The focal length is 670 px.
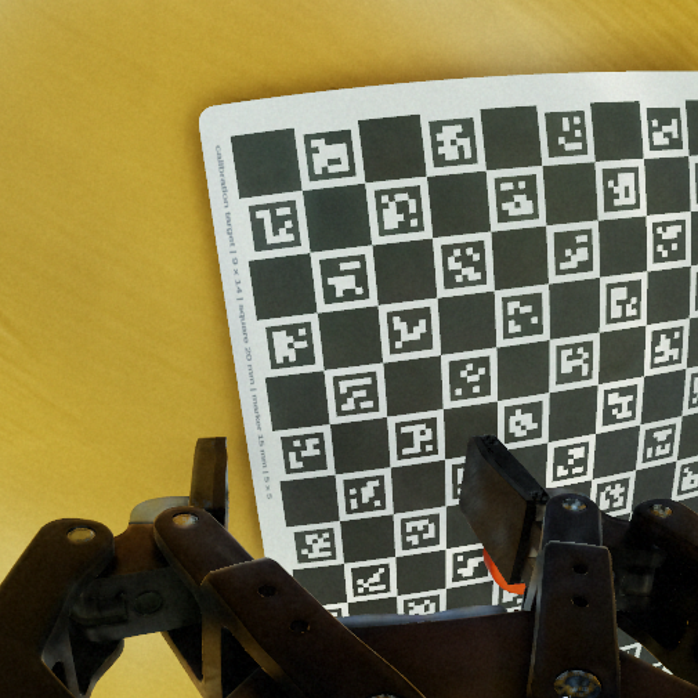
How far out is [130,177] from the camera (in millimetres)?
204

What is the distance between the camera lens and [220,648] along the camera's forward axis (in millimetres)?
93

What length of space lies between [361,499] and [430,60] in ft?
0.512

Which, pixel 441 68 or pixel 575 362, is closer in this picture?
pixel 441 68

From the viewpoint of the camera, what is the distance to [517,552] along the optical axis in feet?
0.456

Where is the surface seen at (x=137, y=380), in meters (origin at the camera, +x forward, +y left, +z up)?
(0.224, 0.073, -0.011)

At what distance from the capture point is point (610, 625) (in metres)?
0.086

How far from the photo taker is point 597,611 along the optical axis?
3.52 inches

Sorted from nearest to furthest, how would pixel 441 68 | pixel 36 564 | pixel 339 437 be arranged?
pixel 36 564 < pixel 441 68 < pixel 339 437

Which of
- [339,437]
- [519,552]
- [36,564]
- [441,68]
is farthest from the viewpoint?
[339,437]

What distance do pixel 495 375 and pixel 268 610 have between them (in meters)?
0.159

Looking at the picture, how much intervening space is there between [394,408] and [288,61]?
0.122 m

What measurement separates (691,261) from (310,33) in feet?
0.520

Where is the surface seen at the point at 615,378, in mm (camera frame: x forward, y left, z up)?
(237, -100, -11)

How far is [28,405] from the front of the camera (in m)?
0.220

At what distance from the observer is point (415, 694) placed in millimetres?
73

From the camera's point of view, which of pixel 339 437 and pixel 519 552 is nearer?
pixel 519 552

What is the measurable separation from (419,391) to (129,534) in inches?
5.15

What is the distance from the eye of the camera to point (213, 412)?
0.762ft

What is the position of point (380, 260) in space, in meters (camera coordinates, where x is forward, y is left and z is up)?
(0.214, -0.010, 0.028)

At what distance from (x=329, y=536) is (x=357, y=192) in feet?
0.412

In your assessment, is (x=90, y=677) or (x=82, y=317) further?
(x=82, y=317)

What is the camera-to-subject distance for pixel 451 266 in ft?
0.713
